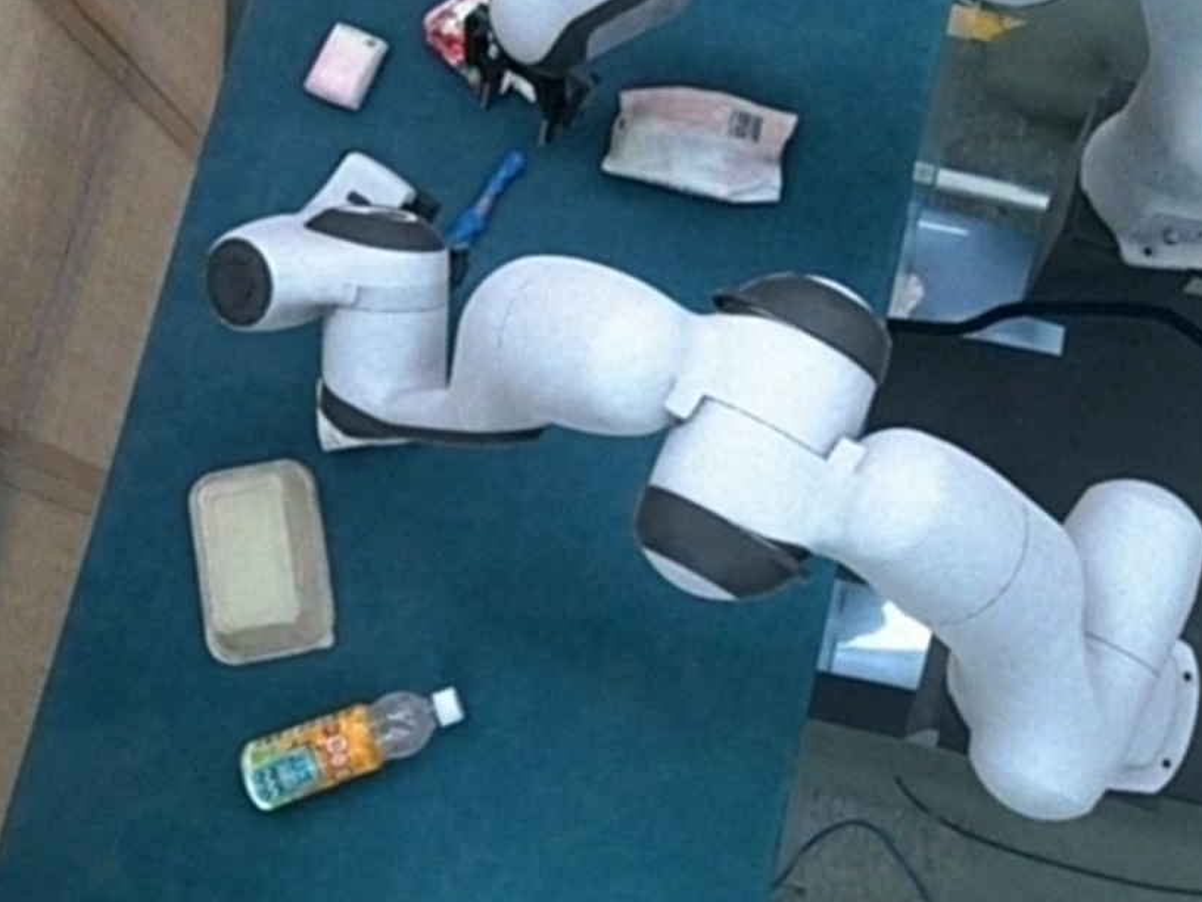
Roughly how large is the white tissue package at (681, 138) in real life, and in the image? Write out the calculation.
True size: about 16.8 cm
Edge pixels: (615, 122), (780, 162)
Apparent size = sqrt((780 - 615)^2 + (162 - 122)^2) = 170 px
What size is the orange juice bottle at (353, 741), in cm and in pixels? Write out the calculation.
True size: about 17.8 cm
Edge pixels: (244, 781), (437, 711)
Apparent size = sqrt((437 - 244)^2 + (781 - 711)^2) = 205 px
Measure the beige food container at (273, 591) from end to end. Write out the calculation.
True size: about 18.3 cm
Edge pixels: (249, 465), (274, 657)
Apparent size = sqrt((274 - 249)^2 + (657 - 465)^2) = 194 px
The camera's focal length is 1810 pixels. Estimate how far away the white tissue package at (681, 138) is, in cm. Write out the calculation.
Distance from the camera = focal length * true size / apparent size = 1810 * 16.8 / 170 = 178.9 cm
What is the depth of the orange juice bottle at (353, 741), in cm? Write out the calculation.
Distance from the camera = focal length * true size / apparent size = 1810 * 17.8 / 205 = 157.2 cm
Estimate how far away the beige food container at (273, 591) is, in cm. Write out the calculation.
Distance from the camera = focal length * true size / apparent size = 1810 * 18.3 / 194 = 170.7 cm
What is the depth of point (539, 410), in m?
1.18
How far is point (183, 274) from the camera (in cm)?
177.9
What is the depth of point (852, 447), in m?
1.14
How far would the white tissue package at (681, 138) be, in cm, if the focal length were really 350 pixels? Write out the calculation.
Distance from the camera = focal length * true size / apparent size = 350 * 16.8 / 170 = 34.6 cm
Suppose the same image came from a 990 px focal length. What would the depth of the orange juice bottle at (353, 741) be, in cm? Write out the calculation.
Distance from the camera = focal length * true size / apparent size = 990 * 17.8 / 205 = 86.0 cm
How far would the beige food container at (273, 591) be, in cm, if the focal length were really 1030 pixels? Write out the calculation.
Distance from the camera = focal length * true size / apparent size = 1030 * 18.3 / 194 = 97.2 cm
